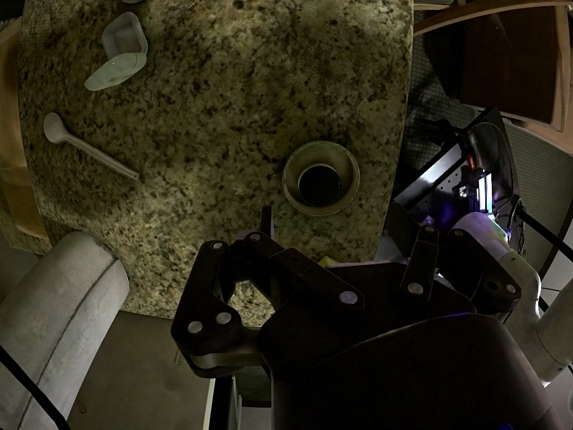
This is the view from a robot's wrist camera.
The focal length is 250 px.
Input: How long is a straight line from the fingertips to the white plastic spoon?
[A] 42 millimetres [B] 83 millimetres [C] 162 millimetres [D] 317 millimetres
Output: [D]
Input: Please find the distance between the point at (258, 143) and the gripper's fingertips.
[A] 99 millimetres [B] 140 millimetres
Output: [A]
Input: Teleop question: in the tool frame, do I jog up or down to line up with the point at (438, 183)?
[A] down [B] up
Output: [A]
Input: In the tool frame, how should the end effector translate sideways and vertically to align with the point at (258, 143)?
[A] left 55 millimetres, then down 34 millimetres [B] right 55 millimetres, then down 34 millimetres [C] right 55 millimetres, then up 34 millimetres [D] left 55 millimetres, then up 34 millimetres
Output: [D]
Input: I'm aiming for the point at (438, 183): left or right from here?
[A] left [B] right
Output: [B]
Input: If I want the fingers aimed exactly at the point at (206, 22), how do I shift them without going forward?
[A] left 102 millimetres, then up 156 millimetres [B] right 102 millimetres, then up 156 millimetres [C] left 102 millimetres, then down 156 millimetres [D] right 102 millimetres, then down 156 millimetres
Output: [A]
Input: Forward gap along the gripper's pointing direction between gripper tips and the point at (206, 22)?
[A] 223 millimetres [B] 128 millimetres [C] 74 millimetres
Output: [C]
